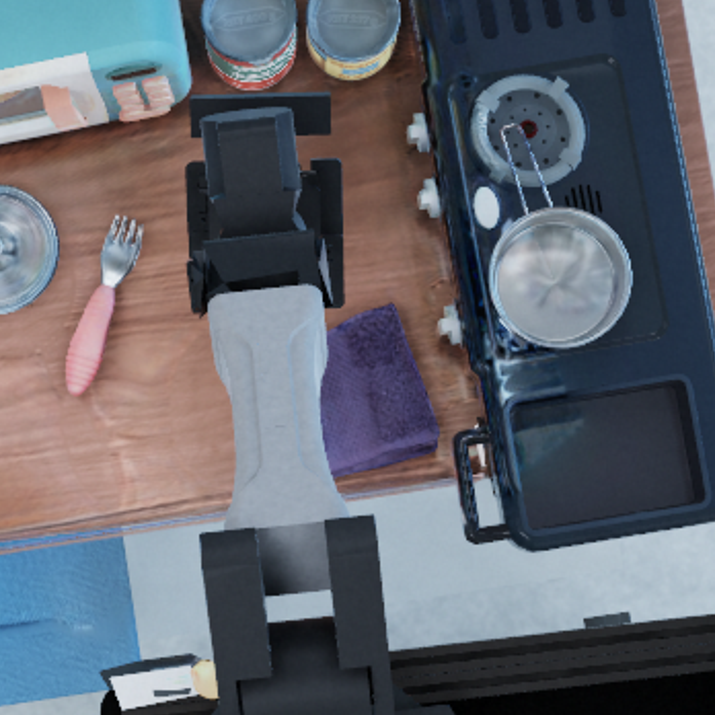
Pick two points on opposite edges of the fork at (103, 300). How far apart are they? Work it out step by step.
Real span ≈ 11.8 cm
Opposite edges: (72, 394), (123, 242)
Span in the image = √((123 − 72)² + (394 − 242)²) = 160 px
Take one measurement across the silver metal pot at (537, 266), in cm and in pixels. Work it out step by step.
Real span ≈ 8.2 cm
Opposite edges: (503, 233), (622, 242)
Span in the image = √((622 − 503)² + (242 − 233)²) = 119 px
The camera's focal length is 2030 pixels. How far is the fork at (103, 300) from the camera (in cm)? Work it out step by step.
Distance = focal length × real span ÷ span in the image = 2030 × 11.8 ÷ 160 = 149.7 cm
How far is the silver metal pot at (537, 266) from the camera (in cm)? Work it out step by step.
Distance = focal length × real span ÷ span in the image = 2030 × 8.2 ÷ 119 = 139.9 cm
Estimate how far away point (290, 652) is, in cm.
105.1
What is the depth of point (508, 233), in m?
1.402
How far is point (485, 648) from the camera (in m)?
1.468
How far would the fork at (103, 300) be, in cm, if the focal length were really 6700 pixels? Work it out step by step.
Distance = focal length × real span ÷ span in the image = 6700 × 11.8 ÷ 160 = 494.1 cm
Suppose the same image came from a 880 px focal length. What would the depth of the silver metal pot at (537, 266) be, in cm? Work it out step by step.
Distance = focal length × real span ÷ span in the image = 880 × 8.2 ÷ 119 = 60.6 cm
